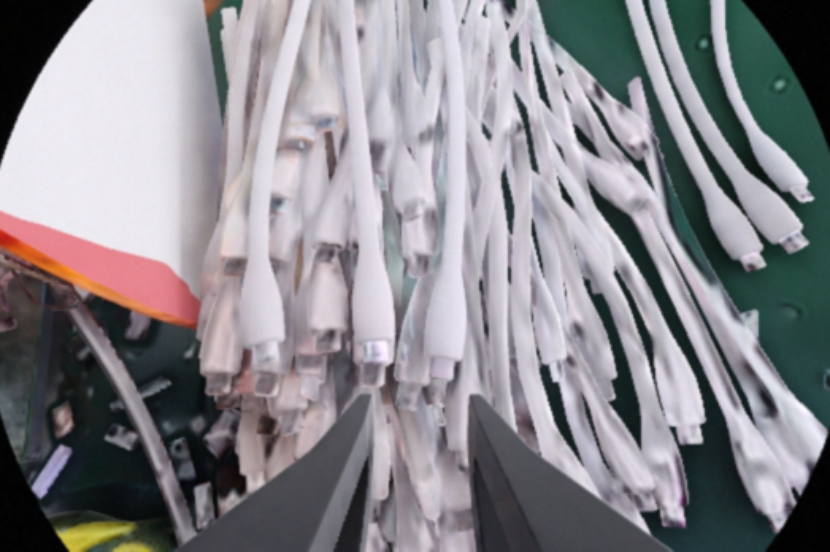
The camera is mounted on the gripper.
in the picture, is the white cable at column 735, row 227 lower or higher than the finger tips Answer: higher
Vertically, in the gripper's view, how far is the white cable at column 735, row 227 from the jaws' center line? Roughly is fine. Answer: 1 centimetre up
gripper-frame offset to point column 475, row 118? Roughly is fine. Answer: 2 centimetres right; 5 centimetres up; 12 centimetres forward
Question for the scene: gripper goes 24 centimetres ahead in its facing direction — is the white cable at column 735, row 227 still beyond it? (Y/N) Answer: N
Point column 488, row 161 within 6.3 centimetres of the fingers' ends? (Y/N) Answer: N
